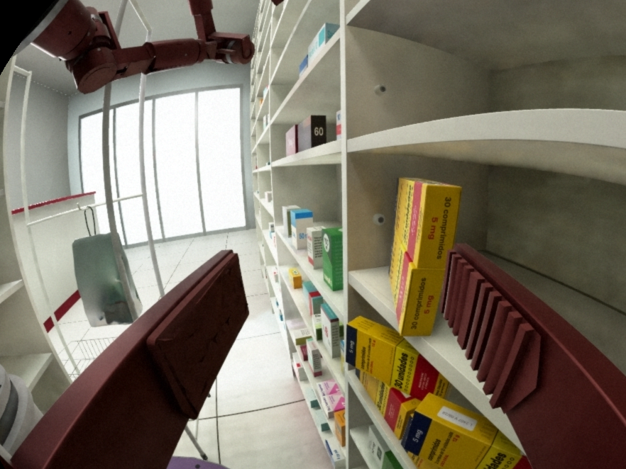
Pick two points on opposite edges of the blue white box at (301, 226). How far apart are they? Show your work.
Actual span ≈ 9.2 cm
Opposite edges: (301, 209), (303, 249)
Span in pixels = √((303 − 301)² + (249 − 209)²) = 40 px
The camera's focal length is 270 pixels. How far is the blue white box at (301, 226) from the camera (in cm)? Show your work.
Depth = focal length × actual span ÷ span in pixels = 270 × 9.2 ÷ 40 = 62.1 cm
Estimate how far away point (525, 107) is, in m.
0.25
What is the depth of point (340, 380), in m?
0.42
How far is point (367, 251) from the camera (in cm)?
30.3
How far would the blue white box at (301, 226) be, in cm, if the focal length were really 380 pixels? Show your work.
Depth = focal length × actual span ÷ span in pixels = 380 × 9.2 ÷ 40 = 87.4 cm
